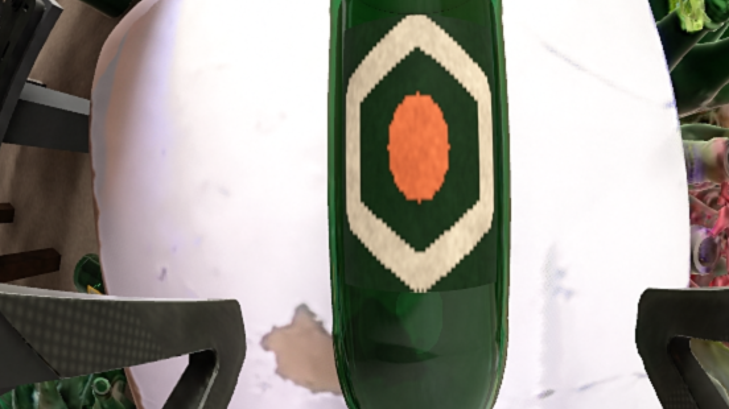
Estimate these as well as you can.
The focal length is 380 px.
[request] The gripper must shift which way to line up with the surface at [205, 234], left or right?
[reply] left
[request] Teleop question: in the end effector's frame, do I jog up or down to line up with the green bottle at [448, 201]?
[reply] up
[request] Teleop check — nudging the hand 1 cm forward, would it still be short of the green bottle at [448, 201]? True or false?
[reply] true
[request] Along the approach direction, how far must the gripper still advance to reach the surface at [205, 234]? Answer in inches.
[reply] roughly 3.7 in
